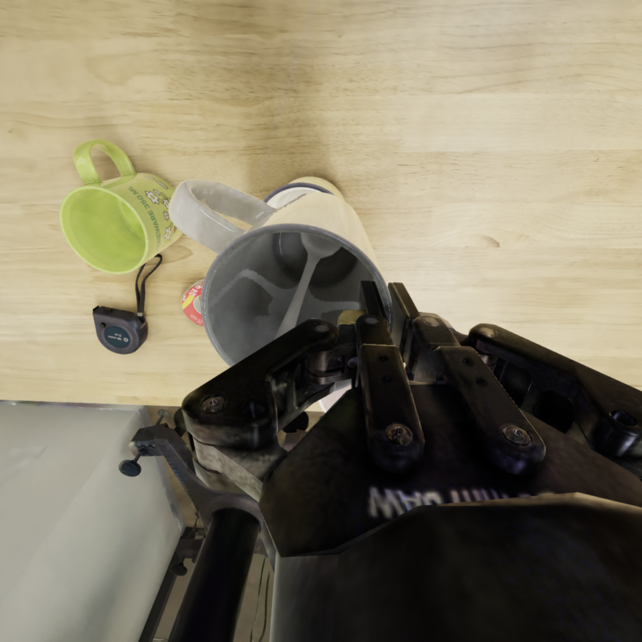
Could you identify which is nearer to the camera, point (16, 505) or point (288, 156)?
point (288, 156)

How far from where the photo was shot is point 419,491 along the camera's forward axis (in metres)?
0.07

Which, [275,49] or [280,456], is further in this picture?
[275,49]

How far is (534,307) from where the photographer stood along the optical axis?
44.2 centimetres

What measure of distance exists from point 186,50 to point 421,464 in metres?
0.42

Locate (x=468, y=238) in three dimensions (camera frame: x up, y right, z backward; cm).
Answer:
(9.6, 17.2, -40.5)

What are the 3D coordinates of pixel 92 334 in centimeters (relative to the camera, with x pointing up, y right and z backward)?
(-2.0, -33.7, -51.2)

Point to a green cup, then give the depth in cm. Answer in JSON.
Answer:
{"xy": [133, 226], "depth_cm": 41.7}

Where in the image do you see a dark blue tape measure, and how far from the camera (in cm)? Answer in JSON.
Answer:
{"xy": [111, 323], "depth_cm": 45.9}

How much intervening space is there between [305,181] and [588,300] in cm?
37.8

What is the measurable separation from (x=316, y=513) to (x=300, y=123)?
1.243ft

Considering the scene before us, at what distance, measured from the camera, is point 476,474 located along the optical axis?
0.240 ft

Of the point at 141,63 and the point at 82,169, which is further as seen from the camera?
the point at 141,63

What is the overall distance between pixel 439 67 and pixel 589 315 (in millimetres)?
346

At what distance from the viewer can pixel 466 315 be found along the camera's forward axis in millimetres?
454

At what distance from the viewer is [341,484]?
0.07 metres

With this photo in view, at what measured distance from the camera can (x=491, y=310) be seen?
448 millimetres

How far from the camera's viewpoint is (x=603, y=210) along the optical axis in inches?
14.92

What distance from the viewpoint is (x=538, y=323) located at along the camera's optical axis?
0.45 meters
